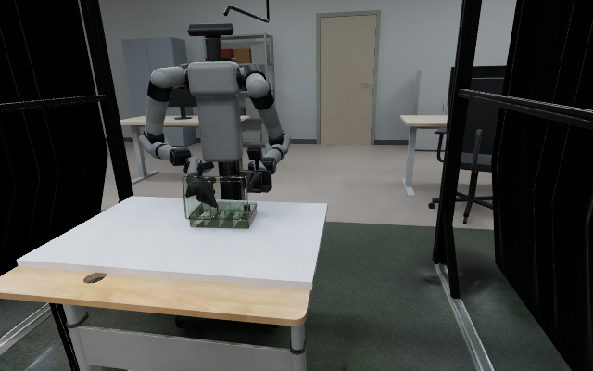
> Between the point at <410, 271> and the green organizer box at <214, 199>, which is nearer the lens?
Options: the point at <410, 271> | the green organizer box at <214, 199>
the green organizer box at <214, 199>
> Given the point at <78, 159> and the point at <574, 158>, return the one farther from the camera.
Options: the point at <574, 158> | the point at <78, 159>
the point at <78, 159>
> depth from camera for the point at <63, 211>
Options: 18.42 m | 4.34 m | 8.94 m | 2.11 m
2.11 m
